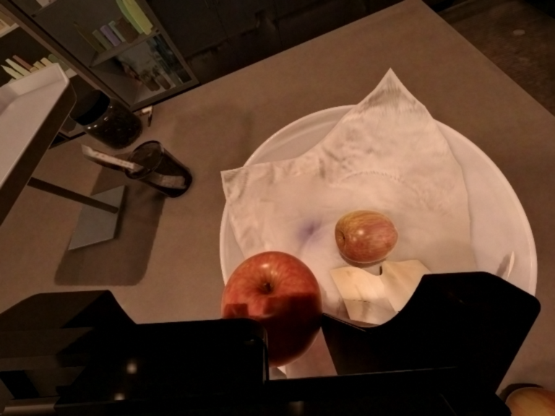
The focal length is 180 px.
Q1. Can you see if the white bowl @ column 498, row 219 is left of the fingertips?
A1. No.

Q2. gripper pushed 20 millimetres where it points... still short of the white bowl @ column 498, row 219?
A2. Yes.

